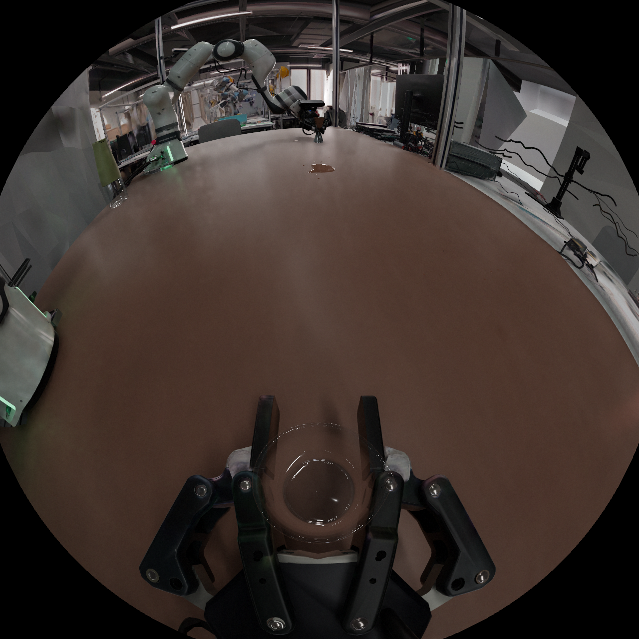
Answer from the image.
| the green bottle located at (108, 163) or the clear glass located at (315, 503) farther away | green bottle |
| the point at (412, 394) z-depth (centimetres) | 16.7 |
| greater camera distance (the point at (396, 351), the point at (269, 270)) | point at (269, 270) |
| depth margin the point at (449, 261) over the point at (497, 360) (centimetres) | 9.2 |
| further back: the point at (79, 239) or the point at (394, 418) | point at (79, 239) |
